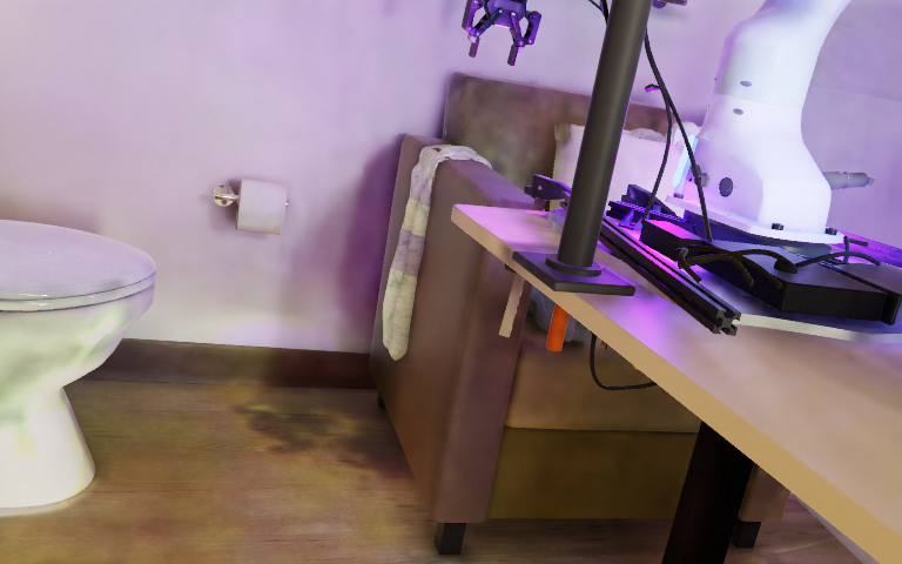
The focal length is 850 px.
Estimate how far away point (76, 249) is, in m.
1.57
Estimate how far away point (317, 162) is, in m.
2.06
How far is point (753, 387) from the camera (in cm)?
61.7
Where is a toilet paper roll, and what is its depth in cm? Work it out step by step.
Location: (256, 200)
Edges: (258, 232), (264, 182)
Apparent span = √((264 − 258)² + (232 − 182)²) = 50 px
Real span ≈ 11.6 cm
Distance = focal length × real span / apparent span = 850 × 11.6 / 50 = 197.2 cm
